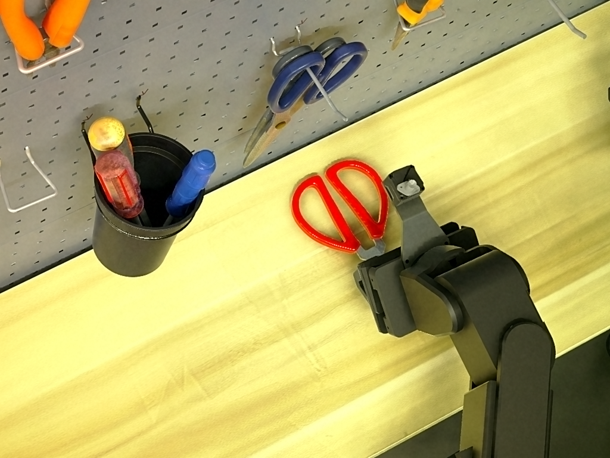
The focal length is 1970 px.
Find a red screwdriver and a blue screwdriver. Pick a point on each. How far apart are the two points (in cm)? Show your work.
Red screwdriver: pixel (114, 176), depth ≈ 143.6 cm
Blue screwdriver: pixel (199, 166), depth ≈ 146.1 cm
Difference in the image plane ≈ 6.1 cm
Depth difference = 146.1 - 143.6 = 2.5 cm
Distance = √(difference in the image plane² + depth difference²) = √(6.1² + 2.5²) = 6.6 cm
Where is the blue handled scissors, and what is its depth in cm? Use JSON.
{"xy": [303, 89], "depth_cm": 159.0}
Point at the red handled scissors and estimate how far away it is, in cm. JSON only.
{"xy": [367, 219], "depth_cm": 181.4}
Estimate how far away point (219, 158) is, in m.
1.757
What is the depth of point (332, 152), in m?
1.843
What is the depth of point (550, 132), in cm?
189.5
